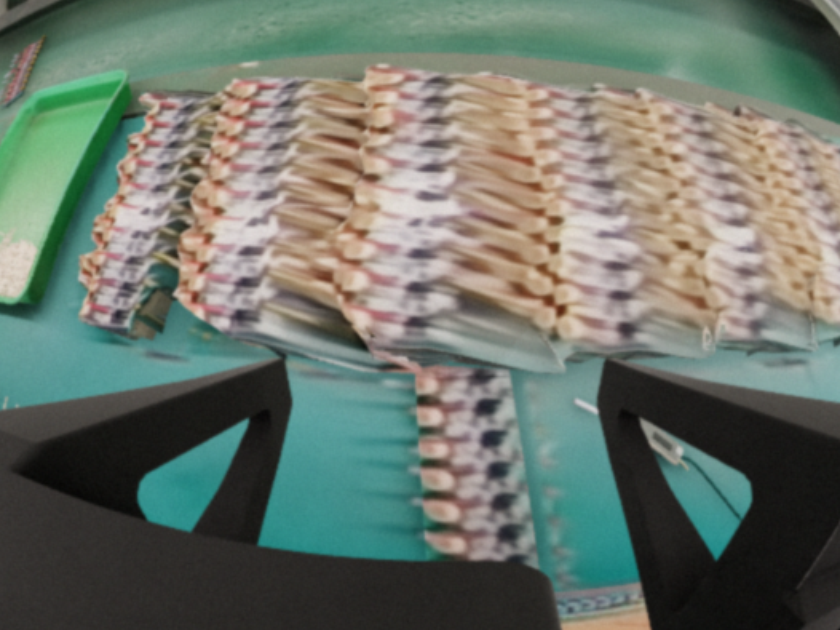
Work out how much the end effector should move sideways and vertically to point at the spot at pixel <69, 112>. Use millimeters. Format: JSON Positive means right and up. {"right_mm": -357, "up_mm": 112}
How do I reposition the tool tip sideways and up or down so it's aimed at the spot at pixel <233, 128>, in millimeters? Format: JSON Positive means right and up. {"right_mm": -121, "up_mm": 67}
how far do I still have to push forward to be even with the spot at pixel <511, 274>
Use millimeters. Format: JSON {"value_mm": 104}
